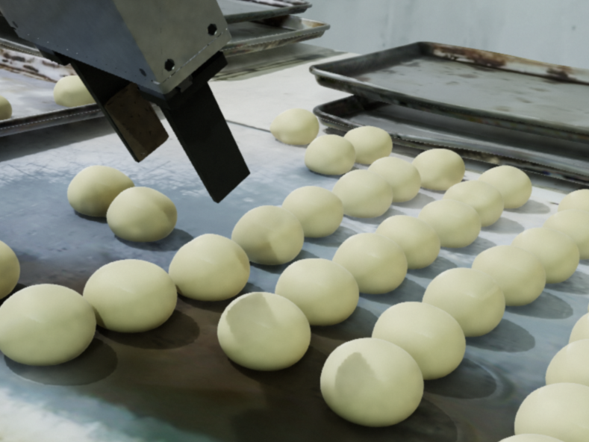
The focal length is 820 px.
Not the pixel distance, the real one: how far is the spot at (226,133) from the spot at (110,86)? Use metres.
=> 0.085 m
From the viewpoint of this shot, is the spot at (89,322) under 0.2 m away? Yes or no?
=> No
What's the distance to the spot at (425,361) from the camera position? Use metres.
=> 0.492 m
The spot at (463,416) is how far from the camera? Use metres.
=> 0.471 m
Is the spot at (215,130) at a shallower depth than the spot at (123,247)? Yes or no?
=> Yes
